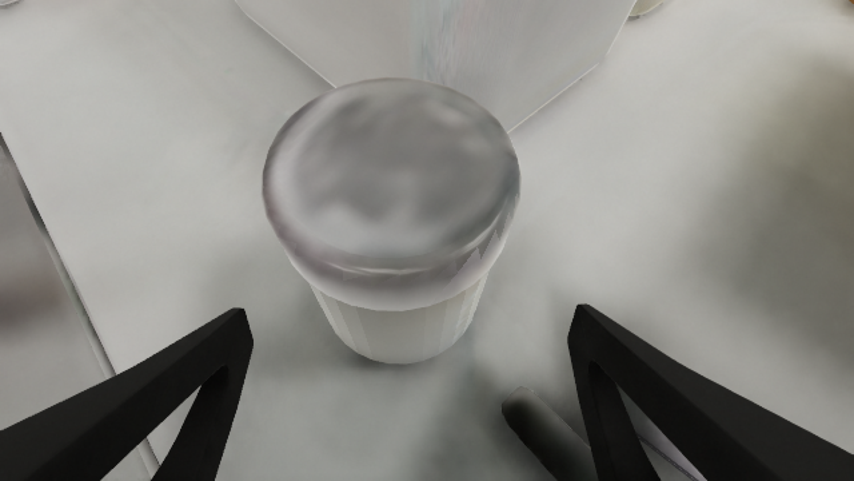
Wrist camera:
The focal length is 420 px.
[request] Estimate the left/right move needed to align the gripper with point <469, 14>. Tell me briefly.
[reply] Probably 1.7 centimetres right.
[request] How far the fingers are from point <457, 66>? Tell me briefly.
[reply] Close to 8.5 centimetres.
[request] How far into the scene is point <469, 14>, counting from the camera? Answer in a sentence.
[reply] It's about 12.2 centimetres away.
[request] What's the distance between the gripper's fingertips and point <521, 63>? Tell me briefly.
[reply] Roughly 10.3 centimetres.
